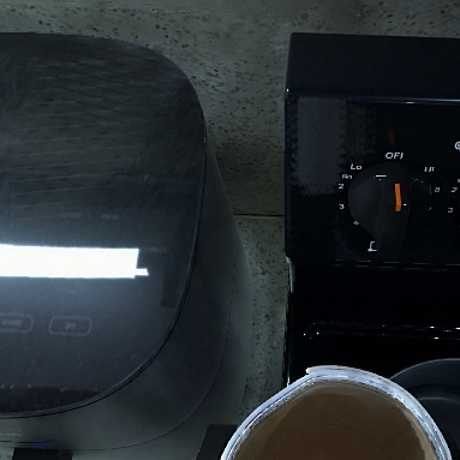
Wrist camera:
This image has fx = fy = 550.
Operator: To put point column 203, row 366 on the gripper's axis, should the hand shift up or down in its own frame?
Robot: down
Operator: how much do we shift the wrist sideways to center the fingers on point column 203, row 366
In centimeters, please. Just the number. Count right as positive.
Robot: -7.6
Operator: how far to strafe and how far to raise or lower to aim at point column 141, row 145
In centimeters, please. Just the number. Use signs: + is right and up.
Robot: -10.7, 10.3
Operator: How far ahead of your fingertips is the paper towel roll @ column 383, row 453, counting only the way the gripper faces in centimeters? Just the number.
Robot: 0.7
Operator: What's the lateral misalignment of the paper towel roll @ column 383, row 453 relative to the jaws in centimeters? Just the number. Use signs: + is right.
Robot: 1.6
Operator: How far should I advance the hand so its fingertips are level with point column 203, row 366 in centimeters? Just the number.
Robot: 24.2
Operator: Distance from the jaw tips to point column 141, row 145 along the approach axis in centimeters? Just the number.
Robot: 21.1
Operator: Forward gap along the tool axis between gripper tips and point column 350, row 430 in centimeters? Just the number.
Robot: 1.9
